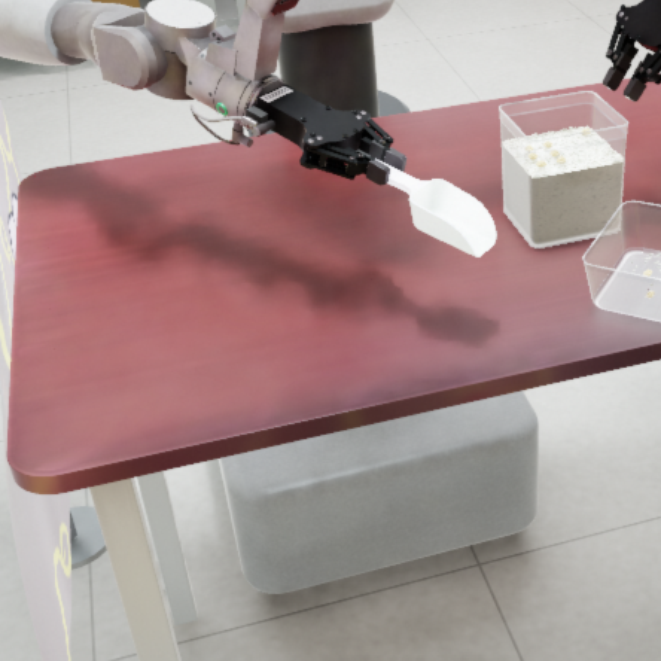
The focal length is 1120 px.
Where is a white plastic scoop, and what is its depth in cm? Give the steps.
Pixel: (474, 224)
Edge pixels: (388, 183), (495, 237)
Apparent size = √((495 − 388)² + (237 − 183)²) = 120 px
Actual size ≈ 10.9 cm
Depth = focal length × actual size ÷ apparent size = 1120 × 10.9 ÷ 120 = 101.7 cm
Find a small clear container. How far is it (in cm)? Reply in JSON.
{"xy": [649, 225], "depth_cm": 115.3}
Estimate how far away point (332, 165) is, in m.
1.020
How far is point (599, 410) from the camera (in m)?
2.133
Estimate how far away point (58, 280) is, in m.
1.156
